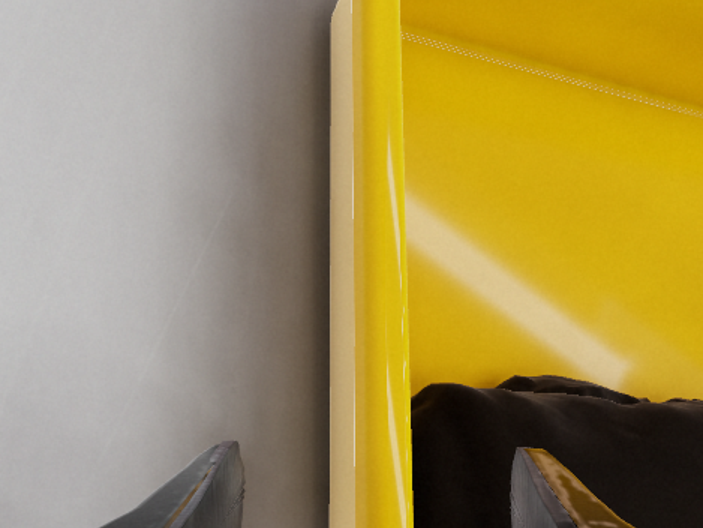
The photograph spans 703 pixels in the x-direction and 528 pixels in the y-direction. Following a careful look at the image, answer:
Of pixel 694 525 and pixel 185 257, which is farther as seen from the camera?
pixel 185 257

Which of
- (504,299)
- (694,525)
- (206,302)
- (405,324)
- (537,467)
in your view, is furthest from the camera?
(504,299)

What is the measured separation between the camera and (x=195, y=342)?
24.5 centimetres

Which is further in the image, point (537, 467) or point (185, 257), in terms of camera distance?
point (185, 257)

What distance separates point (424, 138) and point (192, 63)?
0.08m

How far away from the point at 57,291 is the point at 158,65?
3.14 inches

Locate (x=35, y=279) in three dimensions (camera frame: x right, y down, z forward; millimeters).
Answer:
(-87, 4, 231)

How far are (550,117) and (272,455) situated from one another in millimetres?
171

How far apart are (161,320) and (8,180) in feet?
0.19

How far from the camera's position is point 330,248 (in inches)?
10.55

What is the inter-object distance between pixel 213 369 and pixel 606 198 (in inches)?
6.72

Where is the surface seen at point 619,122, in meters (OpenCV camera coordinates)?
(0.108, -0.057, 0.343)

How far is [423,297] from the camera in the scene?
279mm

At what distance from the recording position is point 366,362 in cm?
19.5

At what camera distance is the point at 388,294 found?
0.20 m

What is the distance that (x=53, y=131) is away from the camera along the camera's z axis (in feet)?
0.81

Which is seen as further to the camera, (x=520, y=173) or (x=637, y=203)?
(x=637, y=203)

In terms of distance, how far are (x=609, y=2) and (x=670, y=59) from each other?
47 mm

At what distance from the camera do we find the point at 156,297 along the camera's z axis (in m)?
0.24

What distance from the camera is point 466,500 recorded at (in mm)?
198

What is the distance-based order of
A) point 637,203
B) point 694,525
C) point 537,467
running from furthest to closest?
point 637,203 > point 694,525 > point 537,467

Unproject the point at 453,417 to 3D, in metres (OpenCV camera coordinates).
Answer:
(0.026, 0.040, 0.216)

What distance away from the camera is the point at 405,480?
18.7cm
